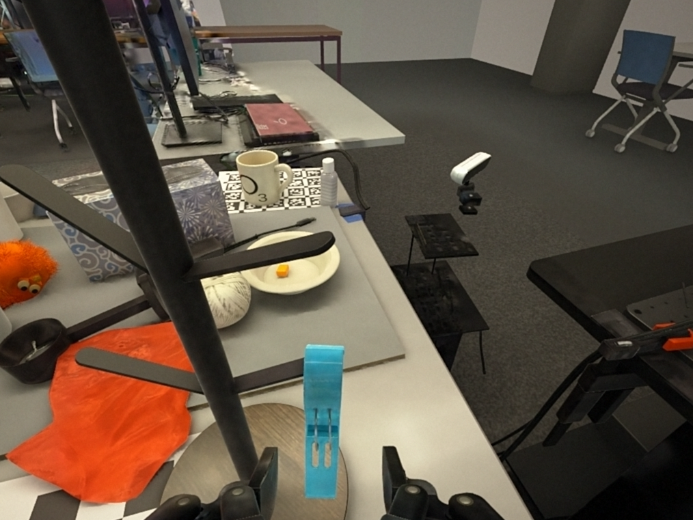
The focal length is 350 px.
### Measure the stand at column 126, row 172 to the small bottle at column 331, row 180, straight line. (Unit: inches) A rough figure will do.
24 in

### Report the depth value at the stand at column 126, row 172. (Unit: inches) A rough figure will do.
5 in

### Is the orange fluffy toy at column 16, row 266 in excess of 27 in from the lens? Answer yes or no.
no

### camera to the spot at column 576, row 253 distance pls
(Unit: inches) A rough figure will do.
22 in

